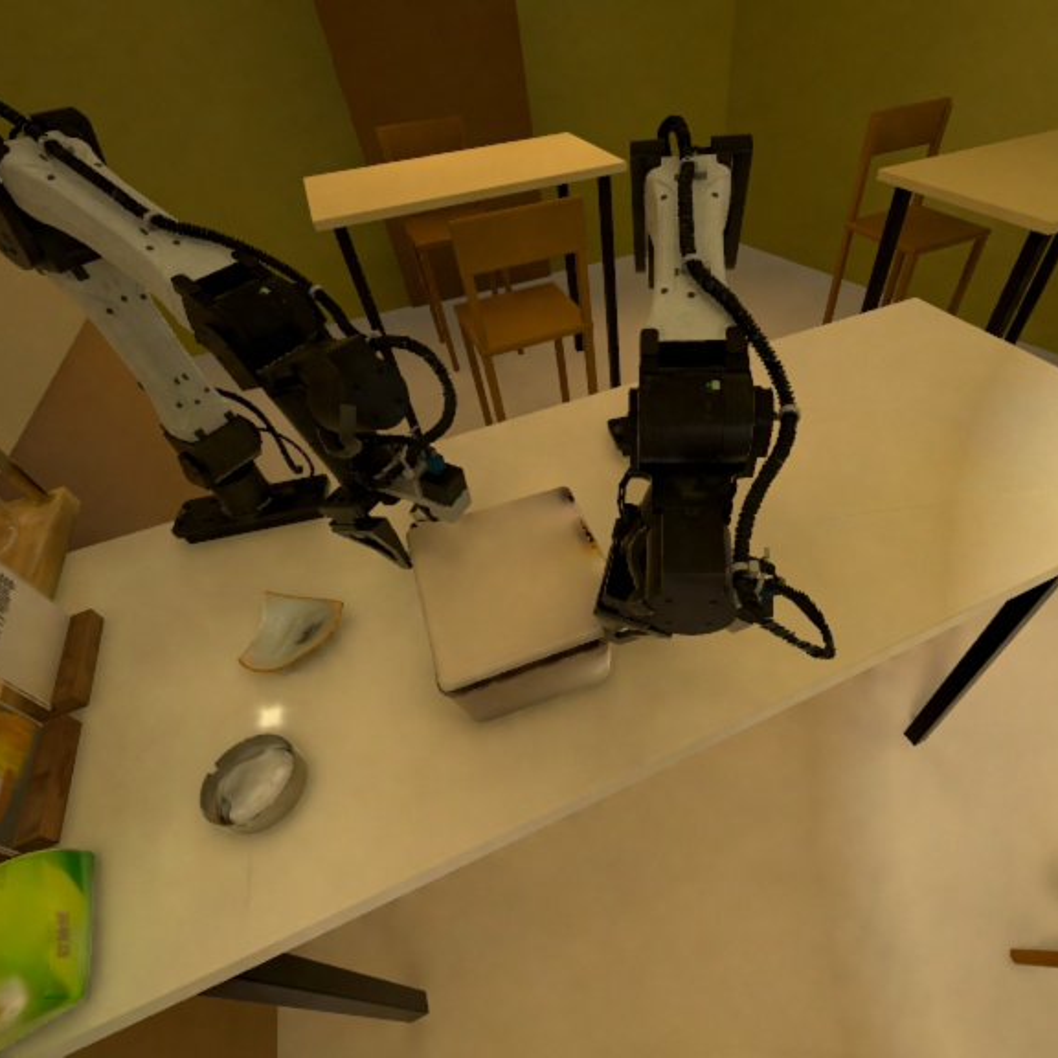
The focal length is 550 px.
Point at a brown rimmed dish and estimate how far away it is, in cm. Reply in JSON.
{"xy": [305, 627], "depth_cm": 64.3}
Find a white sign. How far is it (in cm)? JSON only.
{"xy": [52, 652], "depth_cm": 60.7}
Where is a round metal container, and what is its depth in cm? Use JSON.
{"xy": [276, 776], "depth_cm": 52.6}
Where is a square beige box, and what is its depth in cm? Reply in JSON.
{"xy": [491, 588], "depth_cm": 53.6}
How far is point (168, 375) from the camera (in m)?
0.596
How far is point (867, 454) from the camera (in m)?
0.805
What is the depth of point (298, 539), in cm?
75.6
